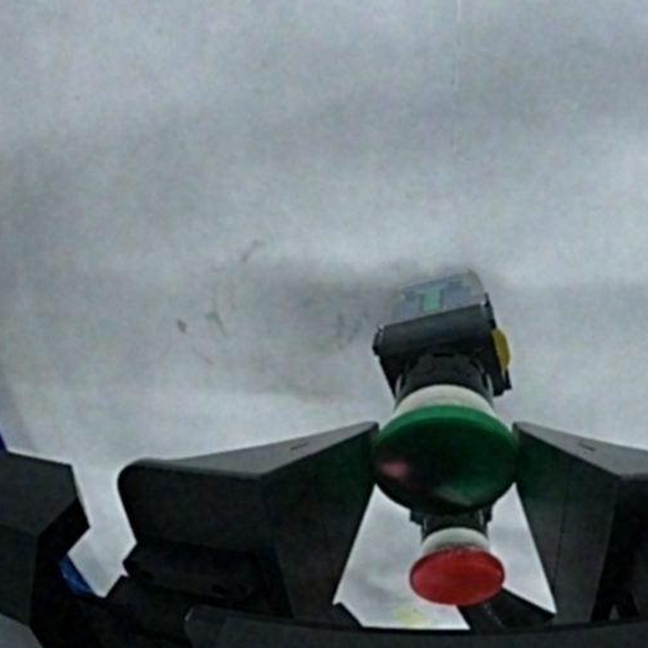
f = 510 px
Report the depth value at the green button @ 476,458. Approximately 115 mm.
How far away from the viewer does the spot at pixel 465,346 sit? Approximately 149 mm.
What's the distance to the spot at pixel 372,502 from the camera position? Approximately 276 mm.
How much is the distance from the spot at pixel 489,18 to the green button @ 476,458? Approximately 152 mm.
